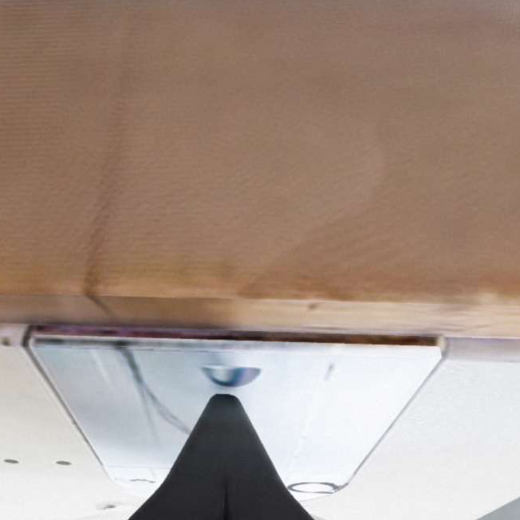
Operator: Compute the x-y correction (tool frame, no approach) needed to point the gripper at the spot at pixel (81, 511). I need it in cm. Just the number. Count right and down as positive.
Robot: [-4.9, +10.3]
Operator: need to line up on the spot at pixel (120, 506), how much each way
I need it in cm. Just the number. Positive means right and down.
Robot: [-3.4, +9.2]
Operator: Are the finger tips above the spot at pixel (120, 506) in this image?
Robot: yes
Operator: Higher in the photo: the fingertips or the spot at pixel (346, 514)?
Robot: the fingertips
